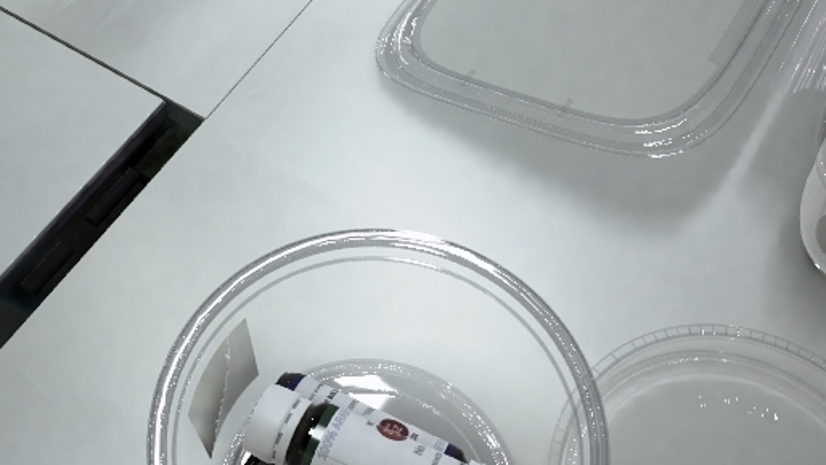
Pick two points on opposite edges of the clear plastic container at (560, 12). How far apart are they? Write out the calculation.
True span ~ 15.6 cm
Edges: (394, 12), (796, 12)
Span in the image = 796 - 394 = 402 px
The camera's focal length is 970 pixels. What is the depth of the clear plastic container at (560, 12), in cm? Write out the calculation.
Depth = focal length * true span / span in the image = 970 * 15.6 / 402 = 37.6 cm
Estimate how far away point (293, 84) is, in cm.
38.9
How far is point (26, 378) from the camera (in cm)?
32.4
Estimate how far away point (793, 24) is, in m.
0.415
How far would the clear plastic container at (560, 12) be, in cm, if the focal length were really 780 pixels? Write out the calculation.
Depth = focal length * true span / span in the image = 780 * 15.6 / 402 = 30.3 cm
